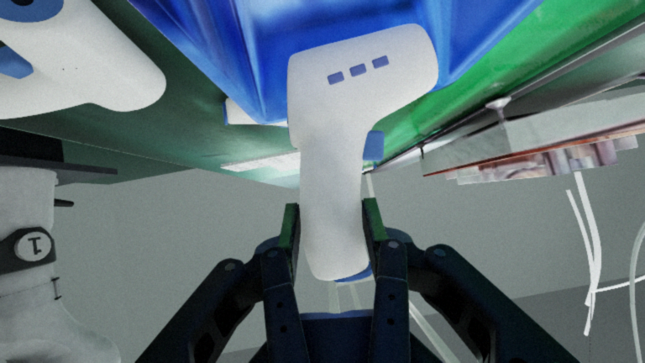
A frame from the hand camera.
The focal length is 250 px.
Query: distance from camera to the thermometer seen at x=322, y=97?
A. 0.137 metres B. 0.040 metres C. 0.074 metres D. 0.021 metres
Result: A
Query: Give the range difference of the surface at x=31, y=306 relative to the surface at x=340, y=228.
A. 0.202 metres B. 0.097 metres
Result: A
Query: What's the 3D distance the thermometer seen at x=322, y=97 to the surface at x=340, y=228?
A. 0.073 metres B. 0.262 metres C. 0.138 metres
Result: A
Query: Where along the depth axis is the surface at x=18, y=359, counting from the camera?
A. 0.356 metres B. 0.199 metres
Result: A
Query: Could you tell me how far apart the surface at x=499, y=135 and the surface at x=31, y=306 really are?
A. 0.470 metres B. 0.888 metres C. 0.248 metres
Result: B
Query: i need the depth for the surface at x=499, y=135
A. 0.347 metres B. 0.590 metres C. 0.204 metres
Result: B
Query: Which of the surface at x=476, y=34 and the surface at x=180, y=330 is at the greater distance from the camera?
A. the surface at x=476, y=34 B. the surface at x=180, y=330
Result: A
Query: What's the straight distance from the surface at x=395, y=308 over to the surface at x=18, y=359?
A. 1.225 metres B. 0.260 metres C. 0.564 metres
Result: C
